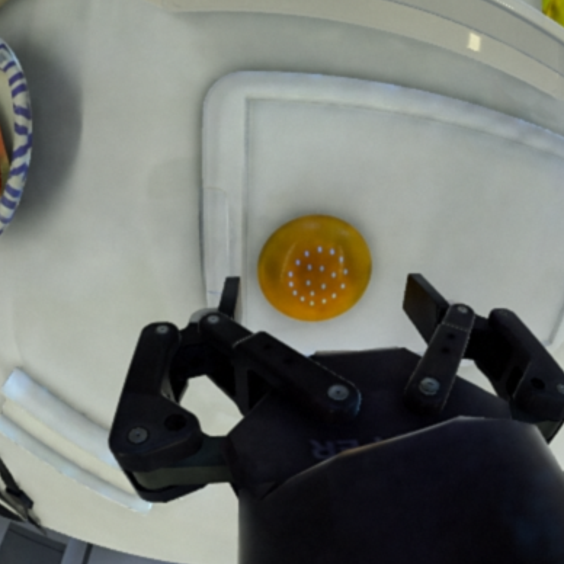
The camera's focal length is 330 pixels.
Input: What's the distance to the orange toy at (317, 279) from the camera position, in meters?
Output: 0.185 m
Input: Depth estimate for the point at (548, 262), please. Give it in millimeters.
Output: 209 mm
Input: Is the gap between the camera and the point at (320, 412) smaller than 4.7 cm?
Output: no
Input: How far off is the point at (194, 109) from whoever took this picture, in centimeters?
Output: 16.4 cm
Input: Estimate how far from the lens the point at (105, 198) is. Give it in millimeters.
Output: 182 mm
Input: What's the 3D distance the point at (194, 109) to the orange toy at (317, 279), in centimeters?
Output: 12.1 cm
